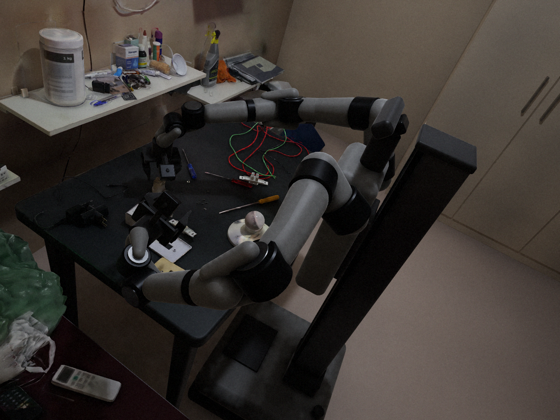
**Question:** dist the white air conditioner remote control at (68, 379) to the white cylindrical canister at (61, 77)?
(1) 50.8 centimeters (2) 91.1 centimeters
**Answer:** 2

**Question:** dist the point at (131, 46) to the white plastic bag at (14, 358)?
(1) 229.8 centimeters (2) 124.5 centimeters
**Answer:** 2

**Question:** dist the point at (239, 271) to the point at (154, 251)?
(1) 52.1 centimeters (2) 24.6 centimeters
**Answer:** 1

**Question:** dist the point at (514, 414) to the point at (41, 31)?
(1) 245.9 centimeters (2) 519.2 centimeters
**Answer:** 1

